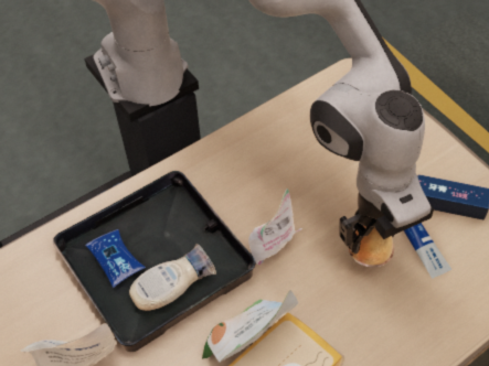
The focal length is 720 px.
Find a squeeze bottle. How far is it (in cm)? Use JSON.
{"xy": [155, 279], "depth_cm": 125.3}
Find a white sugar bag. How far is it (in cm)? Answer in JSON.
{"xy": [73, 354], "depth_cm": 111.2}
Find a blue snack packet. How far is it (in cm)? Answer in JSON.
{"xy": [114, 269], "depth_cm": 129.2}
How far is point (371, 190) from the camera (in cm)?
110.6
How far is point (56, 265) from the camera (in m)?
1.323
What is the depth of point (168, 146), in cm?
164.4
